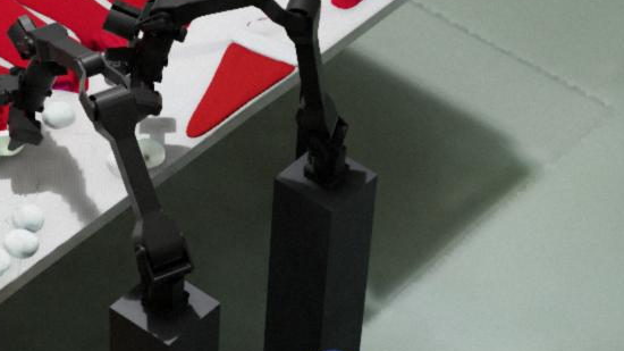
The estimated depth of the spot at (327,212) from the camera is 4.42m.
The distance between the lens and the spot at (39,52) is 4.27m.
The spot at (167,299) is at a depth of 4.16m.
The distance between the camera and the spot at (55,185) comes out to 4.42m.
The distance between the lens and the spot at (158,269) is 4.15m.
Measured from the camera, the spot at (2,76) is 4.38m away.
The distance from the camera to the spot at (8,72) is 4.47m.
